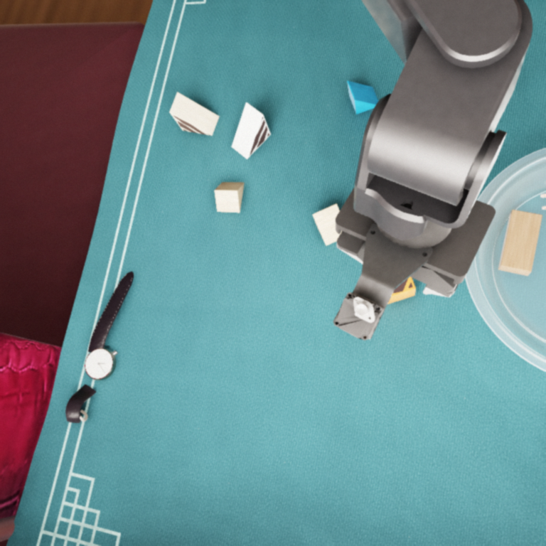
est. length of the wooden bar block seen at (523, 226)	6 centimeters
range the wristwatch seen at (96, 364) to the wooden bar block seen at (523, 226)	46 centimeters
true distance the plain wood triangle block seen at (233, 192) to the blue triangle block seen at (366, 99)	18 centimeters
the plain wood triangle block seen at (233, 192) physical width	3 centimeters
